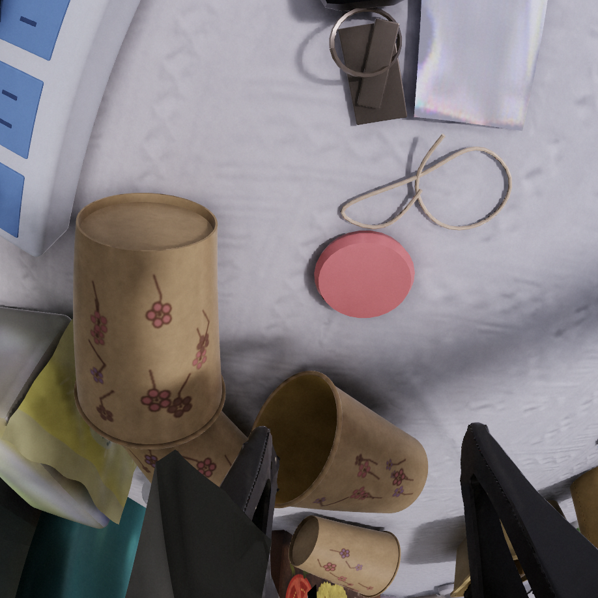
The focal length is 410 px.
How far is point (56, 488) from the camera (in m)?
0.162
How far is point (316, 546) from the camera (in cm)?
28.5
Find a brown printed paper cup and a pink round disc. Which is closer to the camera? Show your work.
Brown printed paper cup: pixel (129, 290), depth ≈ 11.4 cm
Pink round disc: pixel (383, 279), depth ≈ 16.5 cm
Depths: 11.4 < 16.5
Answer: brown printed paper cup
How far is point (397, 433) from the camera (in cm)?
20.5
